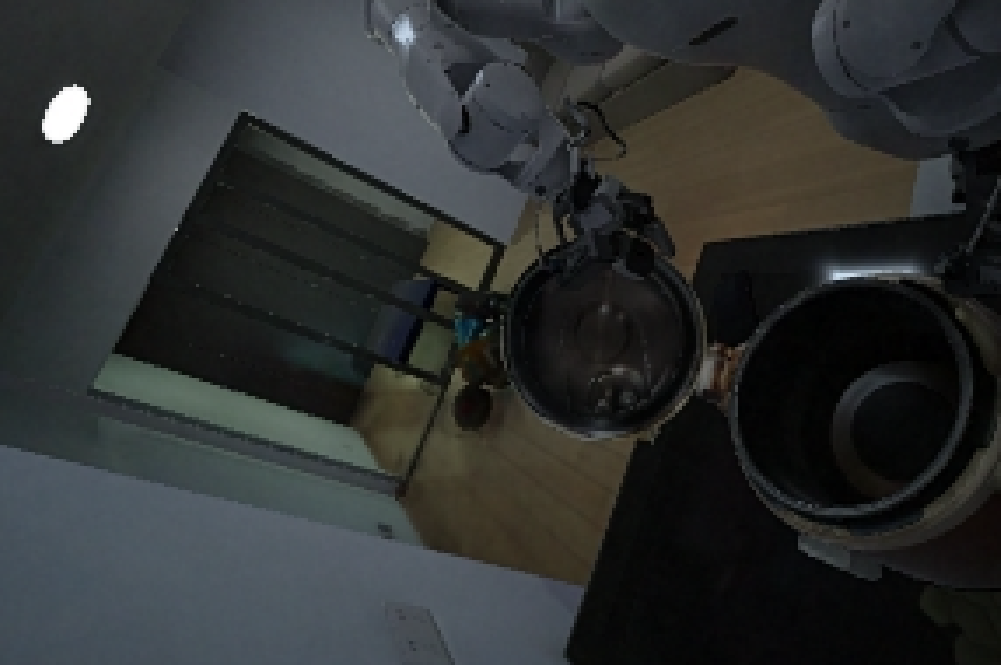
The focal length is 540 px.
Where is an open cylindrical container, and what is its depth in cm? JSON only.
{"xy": [894, 365], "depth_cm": 62.3}
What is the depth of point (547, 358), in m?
0.742
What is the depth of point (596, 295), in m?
0.760
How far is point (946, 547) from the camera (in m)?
0.454
